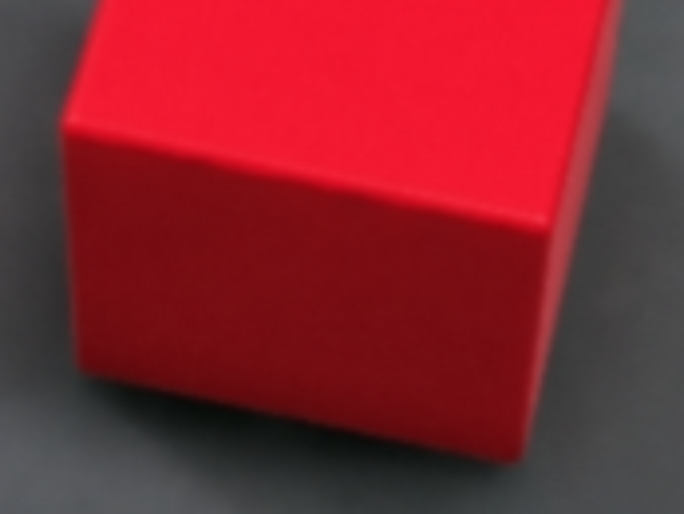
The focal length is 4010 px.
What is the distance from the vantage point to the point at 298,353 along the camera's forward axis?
0.309 m

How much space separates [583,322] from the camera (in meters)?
0.324

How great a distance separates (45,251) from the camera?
32.6 cm

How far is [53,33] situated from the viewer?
337 millimetres

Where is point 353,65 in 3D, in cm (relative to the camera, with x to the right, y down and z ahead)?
(0.1, -1.4, 29.2)

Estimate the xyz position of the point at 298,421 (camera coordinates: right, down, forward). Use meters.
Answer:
(-0.003, 0.013, 0.319)

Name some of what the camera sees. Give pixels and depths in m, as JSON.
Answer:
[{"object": "red cube", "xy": [235, 144], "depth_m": 0.288}]

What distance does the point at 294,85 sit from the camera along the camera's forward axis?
29.1cm

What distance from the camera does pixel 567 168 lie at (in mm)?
289

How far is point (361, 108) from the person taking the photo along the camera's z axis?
29.0 cm

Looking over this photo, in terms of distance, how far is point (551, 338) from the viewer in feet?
1.061
